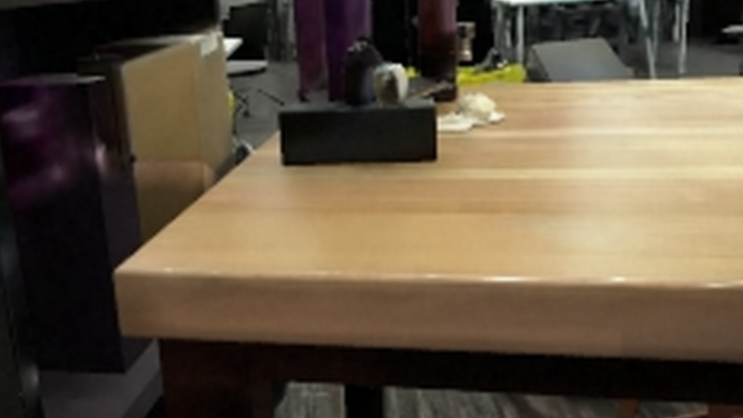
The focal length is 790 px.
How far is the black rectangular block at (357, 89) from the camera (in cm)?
57.9
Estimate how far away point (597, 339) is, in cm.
35.9
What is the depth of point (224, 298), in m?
0.39
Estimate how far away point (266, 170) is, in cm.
58.8
